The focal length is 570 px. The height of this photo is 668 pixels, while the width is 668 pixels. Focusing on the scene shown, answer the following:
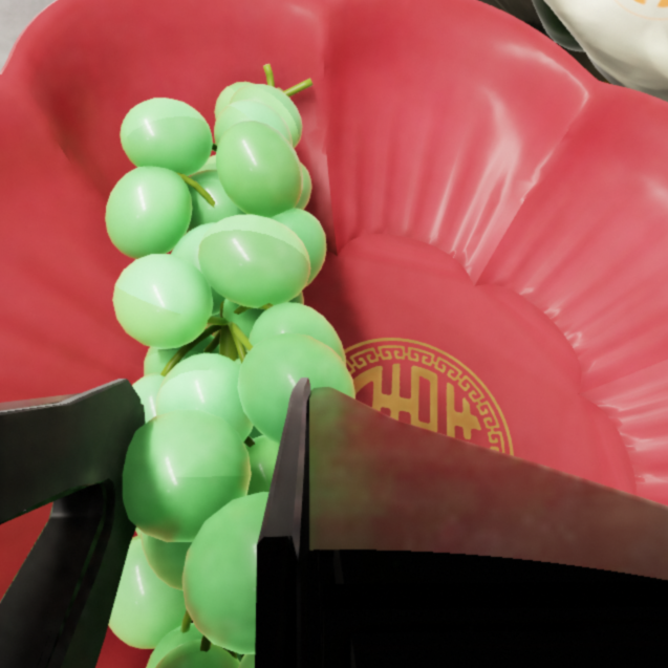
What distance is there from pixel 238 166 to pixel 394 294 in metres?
0.077

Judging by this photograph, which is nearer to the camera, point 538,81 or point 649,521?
point 649,521

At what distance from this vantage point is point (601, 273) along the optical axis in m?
0.183

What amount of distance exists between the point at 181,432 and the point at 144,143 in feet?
0.218

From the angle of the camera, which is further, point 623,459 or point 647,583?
point 623,459

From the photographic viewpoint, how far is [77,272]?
13.4 cm

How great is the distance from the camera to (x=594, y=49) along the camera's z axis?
0.232 m

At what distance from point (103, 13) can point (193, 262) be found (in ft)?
0.242

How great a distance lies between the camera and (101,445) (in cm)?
6.3

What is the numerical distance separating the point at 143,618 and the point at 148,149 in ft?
0.280

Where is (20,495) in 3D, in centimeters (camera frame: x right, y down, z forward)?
(-2.6, 1.3, 4.7)

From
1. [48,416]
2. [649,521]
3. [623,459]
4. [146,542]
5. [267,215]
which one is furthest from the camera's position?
[623,459]

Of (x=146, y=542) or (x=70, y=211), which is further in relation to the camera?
(x=70, y=211)

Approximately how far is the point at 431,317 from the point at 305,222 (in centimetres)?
7.0

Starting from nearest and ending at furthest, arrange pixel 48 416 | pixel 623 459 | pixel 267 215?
pixel 48 416
pixel 267 215
pixel 623 459

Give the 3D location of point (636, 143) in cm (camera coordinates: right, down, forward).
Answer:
(9.5, -6.0, 17.9)

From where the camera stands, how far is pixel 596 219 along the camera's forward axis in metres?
0.185

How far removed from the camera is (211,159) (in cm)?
15.1

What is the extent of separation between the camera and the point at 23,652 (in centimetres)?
5.5

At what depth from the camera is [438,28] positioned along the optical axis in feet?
0.581

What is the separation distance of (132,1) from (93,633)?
142mm

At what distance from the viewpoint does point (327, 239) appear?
0.176 meters

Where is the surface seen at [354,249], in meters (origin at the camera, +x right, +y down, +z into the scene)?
(0.007, -0.027, 0.179)
